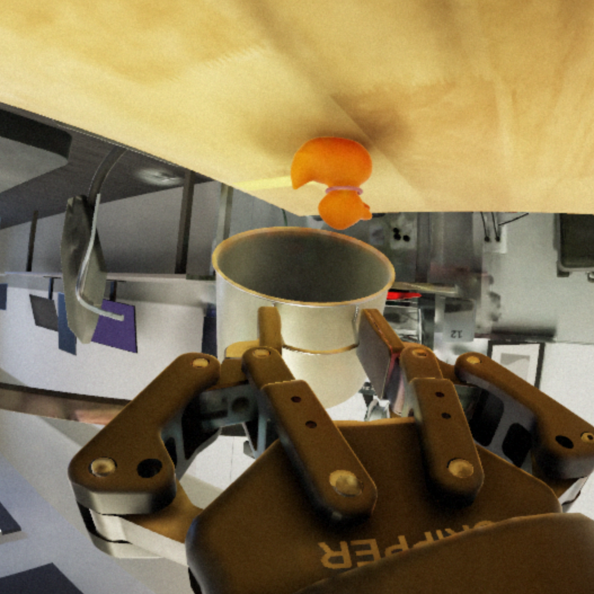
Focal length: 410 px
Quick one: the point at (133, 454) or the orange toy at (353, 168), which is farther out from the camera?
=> orange toy at (353, 168)
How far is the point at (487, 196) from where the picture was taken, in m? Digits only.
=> 0.306
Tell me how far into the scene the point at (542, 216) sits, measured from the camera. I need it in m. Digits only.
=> 1.687
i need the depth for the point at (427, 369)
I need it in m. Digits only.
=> 0.119
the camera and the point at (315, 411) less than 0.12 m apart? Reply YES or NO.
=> YES.
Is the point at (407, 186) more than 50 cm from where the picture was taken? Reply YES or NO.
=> NO.
